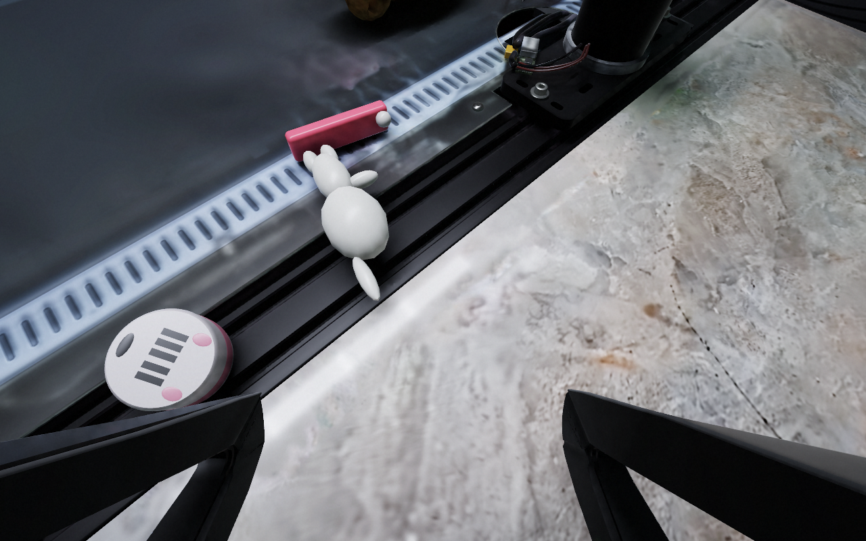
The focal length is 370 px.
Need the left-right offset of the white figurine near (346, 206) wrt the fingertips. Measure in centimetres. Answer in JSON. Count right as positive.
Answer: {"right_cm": -4}
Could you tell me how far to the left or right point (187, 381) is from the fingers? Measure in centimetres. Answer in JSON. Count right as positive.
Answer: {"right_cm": -11}
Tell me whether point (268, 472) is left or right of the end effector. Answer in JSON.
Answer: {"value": "left"}
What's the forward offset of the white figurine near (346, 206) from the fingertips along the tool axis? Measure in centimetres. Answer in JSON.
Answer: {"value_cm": 12}
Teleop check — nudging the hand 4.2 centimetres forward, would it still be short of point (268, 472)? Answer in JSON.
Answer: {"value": true}
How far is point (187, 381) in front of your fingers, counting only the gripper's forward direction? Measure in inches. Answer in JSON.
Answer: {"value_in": 3}
